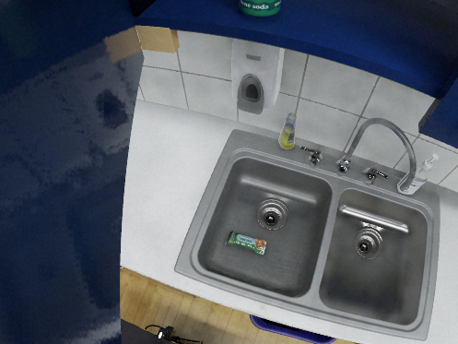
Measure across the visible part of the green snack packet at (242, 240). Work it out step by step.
Physical span ≈ 13.0 cm
Endpoints: (228, 236), (265, 247)
Span in the image = √((265 - 228)² + (247 - 236)²) = 39 px
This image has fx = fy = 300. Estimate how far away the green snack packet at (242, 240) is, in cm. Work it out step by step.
Depth = focal length · physical span / span in the image = 300 · 13.0 / 39 = 100.0 cm
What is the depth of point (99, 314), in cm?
22.2
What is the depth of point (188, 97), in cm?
104.0
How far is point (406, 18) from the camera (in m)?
0.393
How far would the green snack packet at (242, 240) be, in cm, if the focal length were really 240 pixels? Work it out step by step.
Depth = focal length · physical span / span in the image = 240 · 13.0 / 39 = 80.0 cm
